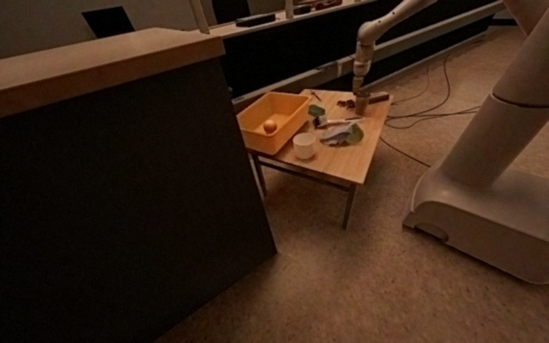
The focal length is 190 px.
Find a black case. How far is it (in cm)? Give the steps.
Location: (260, 20)
Endpoints: (237, 26), (275, 17)
Span in pixels = √((275 − 237)² + (26 − 17)²) = 39 px
Real span ≈ 27.3 cm
Depth = focal length × real span ÷ span in pixels = 190 × 27.3 ÷ 39 = 133.0 cm
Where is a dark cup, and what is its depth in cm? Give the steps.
Location: (363, 103)
Endpoints: (363, 92), (363, 114)
Span in pixels = 114 − 92 = 22 px
Real span ≈ 11.7 cm
Depth = focal length × real span ÷ span in pixels = 190 × 11.7 ÷ 22 = 101.0 cm
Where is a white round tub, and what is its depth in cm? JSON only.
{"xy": [301, 141], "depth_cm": 86.4}
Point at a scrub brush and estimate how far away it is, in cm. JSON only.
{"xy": [319, 120], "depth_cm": 97.3}
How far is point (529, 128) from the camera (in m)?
0.567
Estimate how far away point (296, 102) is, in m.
1.046
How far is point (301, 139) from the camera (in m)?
0.856
